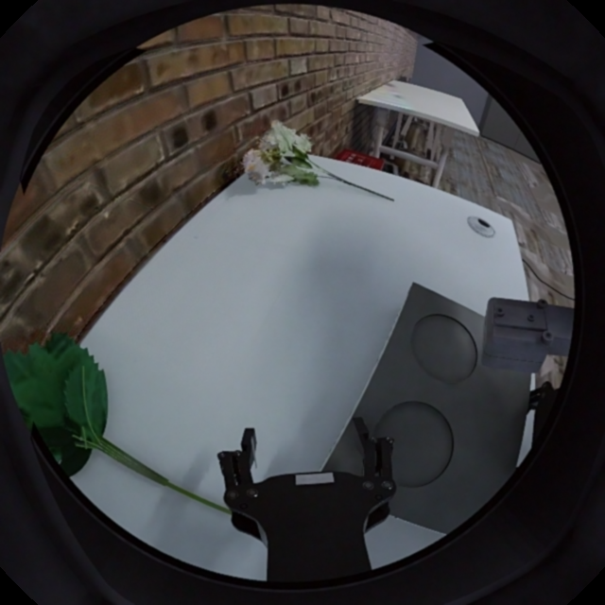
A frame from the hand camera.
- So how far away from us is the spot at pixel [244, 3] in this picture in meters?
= 0.008
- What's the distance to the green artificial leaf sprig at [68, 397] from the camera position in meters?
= 0.193
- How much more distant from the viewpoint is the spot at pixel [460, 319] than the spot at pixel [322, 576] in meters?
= 0.208
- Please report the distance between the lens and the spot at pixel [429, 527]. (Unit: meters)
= 0.158
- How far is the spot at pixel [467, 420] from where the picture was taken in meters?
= 0.212
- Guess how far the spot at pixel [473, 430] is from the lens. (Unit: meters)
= 0.206
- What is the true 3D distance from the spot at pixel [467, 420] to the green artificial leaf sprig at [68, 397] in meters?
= 0.387
